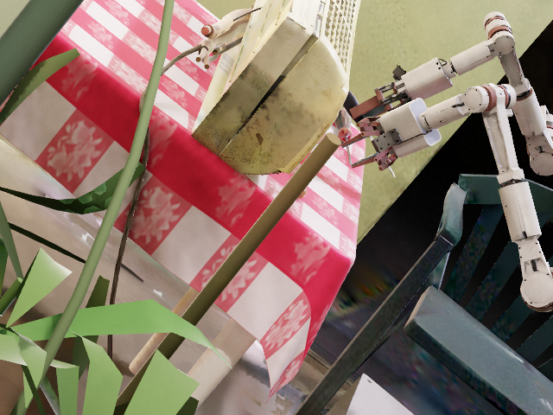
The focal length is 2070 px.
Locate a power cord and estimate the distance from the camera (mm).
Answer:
(131, 213), 3708 mm

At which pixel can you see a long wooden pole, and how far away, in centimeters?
(269, 223), 263.0 centimeters

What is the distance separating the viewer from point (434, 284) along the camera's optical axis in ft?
16.65

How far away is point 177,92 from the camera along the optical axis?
3.85m

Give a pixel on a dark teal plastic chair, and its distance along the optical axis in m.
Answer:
(505, 387), 4.784 m

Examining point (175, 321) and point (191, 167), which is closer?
point (175, 321)

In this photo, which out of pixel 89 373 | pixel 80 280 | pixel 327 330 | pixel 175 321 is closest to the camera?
pixel 89 373

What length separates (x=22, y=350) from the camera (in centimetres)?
209.0

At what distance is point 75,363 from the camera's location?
2511mm

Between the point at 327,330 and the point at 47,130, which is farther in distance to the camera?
the point at 327,330

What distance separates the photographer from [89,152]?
12.128ft

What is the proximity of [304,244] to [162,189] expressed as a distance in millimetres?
275

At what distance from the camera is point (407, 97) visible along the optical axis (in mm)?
4105

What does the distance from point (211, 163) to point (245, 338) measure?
0.36 meters

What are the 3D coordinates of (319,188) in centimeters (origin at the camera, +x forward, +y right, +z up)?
(398.1, 8.2, 3.7)

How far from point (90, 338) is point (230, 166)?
1.25 meters

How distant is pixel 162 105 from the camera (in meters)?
3.73

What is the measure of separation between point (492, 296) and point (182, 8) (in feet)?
4.03

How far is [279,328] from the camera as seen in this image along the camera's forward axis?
3.77 meters

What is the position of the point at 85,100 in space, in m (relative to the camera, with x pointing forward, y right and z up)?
(3.673, -0.339, 0.190)
